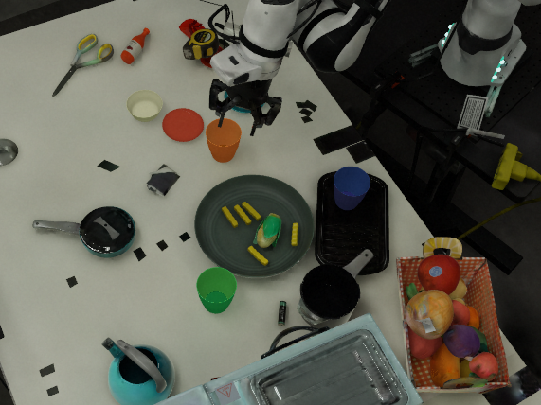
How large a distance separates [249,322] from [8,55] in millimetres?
901

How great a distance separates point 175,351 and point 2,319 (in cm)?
34.7

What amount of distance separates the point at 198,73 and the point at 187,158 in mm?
254

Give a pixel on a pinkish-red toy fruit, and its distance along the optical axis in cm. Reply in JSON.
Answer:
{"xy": [487, 363], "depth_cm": 146.5}

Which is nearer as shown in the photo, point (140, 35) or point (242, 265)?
point (242, 265)

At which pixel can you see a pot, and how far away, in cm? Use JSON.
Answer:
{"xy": [322, 297], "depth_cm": 162.9}

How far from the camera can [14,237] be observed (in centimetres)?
166.0

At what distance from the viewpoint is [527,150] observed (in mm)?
1849

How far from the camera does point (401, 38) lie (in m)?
2.017

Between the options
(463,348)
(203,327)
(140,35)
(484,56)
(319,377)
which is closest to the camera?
(319,377)

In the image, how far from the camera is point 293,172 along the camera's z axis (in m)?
1.795

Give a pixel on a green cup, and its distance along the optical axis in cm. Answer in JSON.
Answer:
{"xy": [212, 291], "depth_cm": 162.0}

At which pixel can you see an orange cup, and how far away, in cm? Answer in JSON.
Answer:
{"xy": [225, 144], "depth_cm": 181.9}

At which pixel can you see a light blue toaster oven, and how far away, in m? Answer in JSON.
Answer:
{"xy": [215, 398], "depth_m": 1.297}

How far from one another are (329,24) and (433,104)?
0.591 metres

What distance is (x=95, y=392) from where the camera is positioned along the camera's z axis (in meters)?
1.495

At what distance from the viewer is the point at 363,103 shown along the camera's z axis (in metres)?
2.915

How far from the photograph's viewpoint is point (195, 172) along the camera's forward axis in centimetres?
177.8

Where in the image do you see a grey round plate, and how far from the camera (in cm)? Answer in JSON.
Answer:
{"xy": [234, 247], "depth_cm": 167.2}

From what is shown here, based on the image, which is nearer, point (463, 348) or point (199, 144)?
point (463, 348)

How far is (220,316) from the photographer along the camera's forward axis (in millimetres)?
1595

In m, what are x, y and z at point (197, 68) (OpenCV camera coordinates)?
(-0.177, -0.325, 1.943)

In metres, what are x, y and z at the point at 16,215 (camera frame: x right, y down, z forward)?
(-0.537, 0.027, 1.690)
